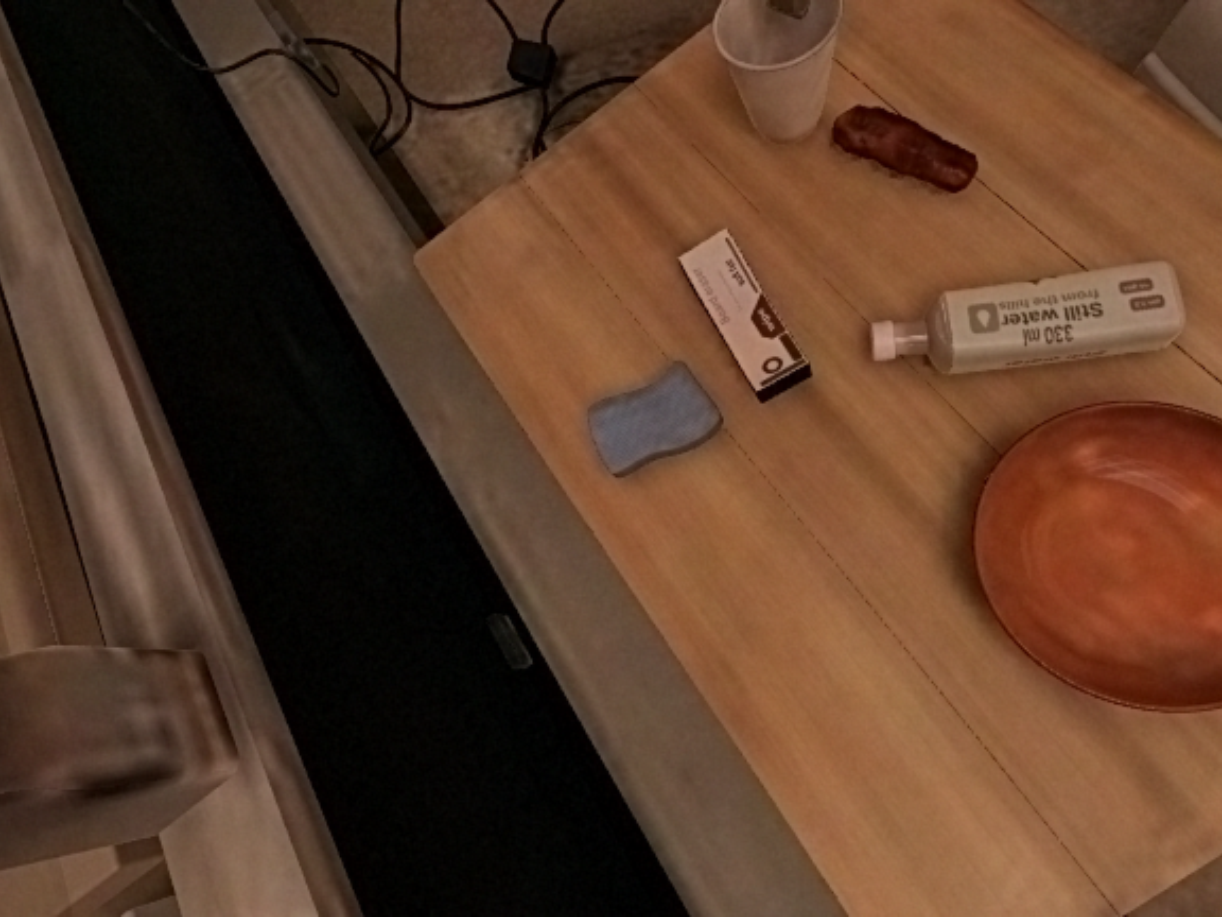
> Estimate the white bottle at (951, 336)'s real width, not how big it looks in the image. Give it in cm.
6.3 centimetres
> The blue grey sponge: how wide (cm)?
6.8 centimetres
> How big is the blue grey sponge along its longest side (cm)?
10.7 centimetres
> Any idea how far the blue grey sponge at (641, 429) is from the reddish brown bumpy bar at (909, 143) (cm)?
33.8 centimetres
> Please report the distance between the lens and the white bottle at (951, 336). Give it in cm.
55.4 centimetres
